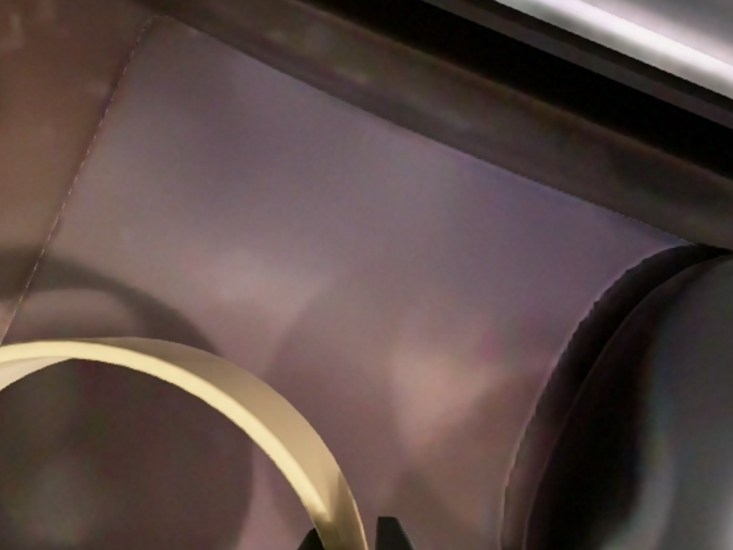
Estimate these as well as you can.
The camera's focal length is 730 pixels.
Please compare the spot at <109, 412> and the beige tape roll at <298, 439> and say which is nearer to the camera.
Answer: beige tape roll at <298, 439>
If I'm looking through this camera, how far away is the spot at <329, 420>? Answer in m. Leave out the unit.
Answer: 0.17
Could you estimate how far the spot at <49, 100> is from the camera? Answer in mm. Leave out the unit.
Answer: 181
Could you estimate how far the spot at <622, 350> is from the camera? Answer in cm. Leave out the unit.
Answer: 16
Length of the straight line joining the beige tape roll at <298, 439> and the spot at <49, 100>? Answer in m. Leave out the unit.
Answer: 0.12
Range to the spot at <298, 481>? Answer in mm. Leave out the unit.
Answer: 96
